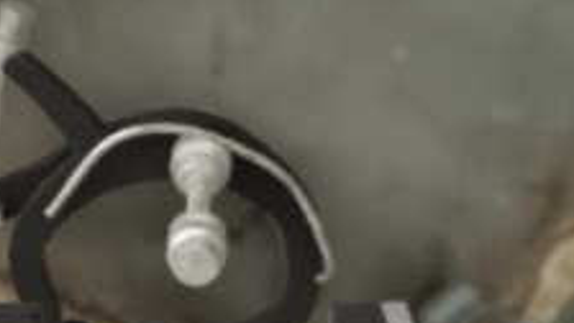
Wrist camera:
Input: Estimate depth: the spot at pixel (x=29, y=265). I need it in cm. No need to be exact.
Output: around 31 cm
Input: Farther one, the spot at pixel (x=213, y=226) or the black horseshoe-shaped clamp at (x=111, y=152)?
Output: the black horseshoe-shaped clamp at (x=111, y=152)
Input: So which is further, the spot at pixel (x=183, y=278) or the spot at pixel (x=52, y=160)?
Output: the spot at pixel (x=52, y=160)
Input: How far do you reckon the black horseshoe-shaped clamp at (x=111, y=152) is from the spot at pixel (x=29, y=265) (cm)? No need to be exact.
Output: around 4 cm
